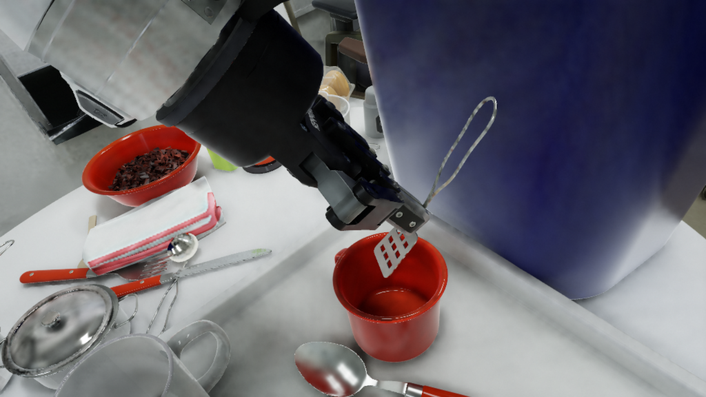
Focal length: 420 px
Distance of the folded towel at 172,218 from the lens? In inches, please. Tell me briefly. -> 20.2 inches.
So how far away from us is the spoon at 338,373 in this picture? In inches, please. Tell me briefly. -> About 14.0 inches.
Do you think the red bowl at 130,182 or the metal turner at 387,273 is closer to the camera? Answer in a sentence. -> The closer one is the metal turner.
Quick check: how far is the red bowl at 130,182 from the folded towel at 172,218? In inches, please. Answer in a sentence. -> I'd say 4.8 inches.
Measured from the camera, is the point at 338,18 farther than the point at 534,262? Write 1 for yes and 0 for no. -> 1
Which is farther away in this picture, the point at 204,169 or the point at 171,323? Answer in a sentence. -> That would be the point at 204,169.
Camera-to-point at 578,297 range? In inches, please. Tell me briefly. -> Somewhere near 15.1 inches.
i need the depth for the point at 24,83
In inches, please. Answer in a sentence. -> The camera is 41.7 inches from the point at 24,83.
